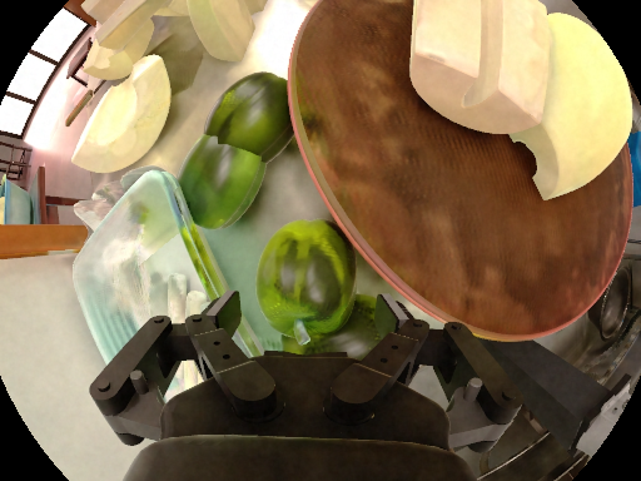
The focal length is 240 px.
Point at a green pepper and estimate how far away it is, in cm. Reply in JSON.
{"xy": [301, 286], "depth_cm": 15.4}
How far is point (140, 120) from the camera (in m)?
0.231
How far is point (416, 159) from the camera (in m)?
0.161
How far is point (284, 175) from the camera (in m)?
0.256
